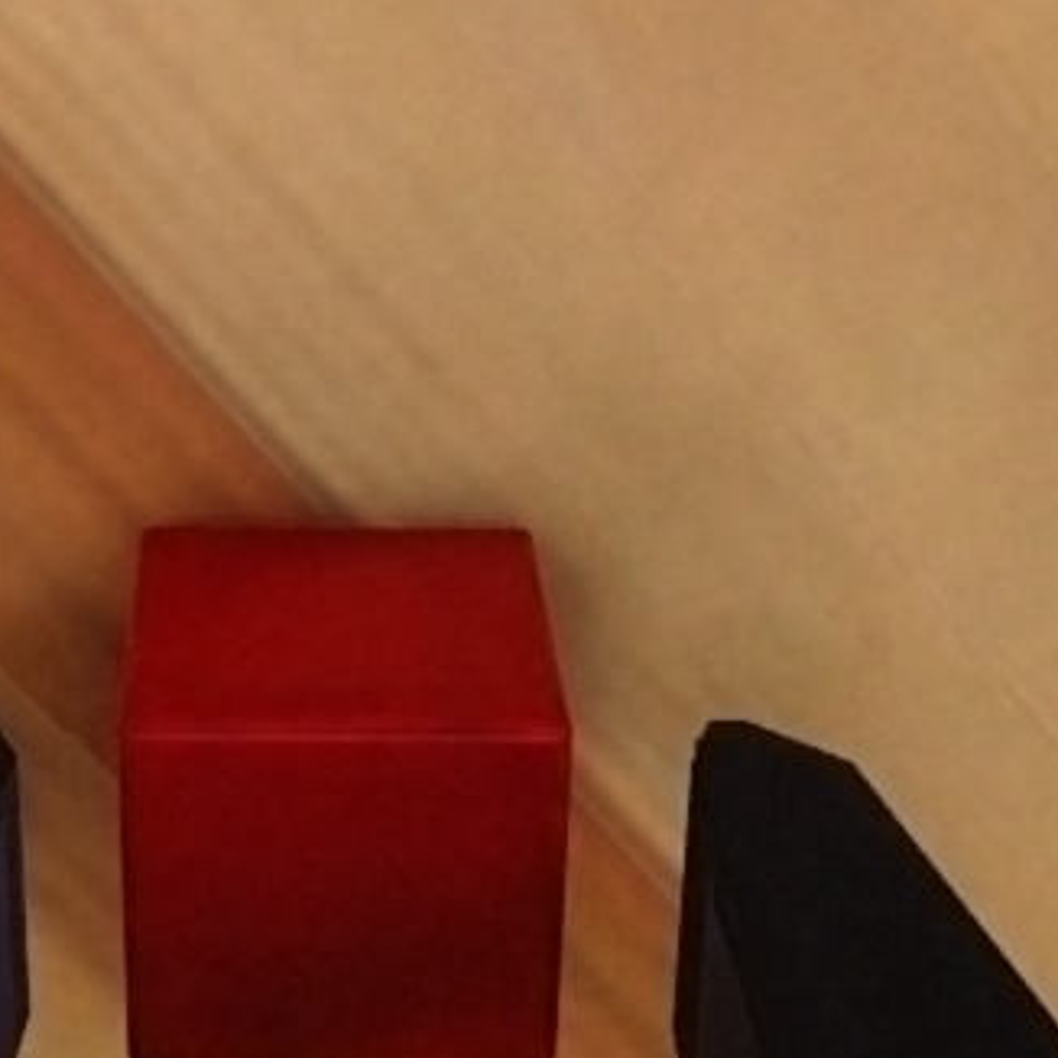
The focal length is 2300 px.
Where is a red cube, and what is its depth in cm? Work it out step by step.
Location: (258, 787)
Edge pixels: (120, 796), (570, 796)
Apparent size = 570 - 120 = 450 px
True size: about 3.0 cm
Depth = focal length * true size / apparent size = 2300 * 3.0 / 450 = 15.3 cm
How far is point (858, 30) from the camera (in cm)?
16.5
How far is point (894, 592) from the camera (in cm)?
18.1
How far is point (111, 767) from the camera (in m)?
0.187
